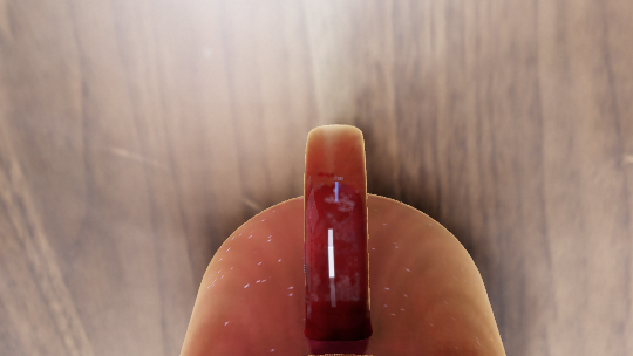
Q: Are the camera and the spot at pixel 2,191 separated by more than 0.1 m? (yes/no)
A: Yes
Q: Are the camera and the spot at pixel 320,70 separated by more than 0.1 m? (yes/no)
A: Yes
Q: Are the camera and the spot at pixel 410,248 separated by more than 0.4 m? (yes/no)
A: No
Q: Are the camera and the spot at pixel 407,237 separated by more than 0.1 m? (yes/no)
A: Yes
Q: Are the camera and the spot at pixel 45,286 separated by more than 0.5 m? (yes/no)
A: No
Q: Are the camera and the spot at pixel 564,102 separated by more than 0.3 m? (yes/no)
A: No
